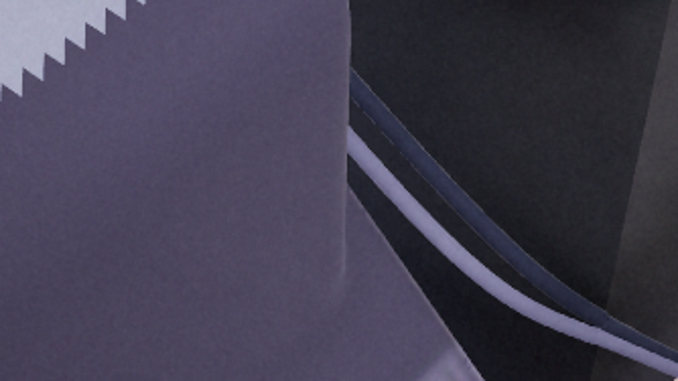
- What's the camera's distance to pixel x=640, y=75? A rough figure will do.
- about 62 centimeters
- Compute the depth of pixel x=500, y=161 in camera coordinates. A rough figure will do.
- about 71 centimeters
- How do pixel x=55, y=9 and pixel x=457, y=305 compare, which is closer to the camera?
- pixel x=55, y=9
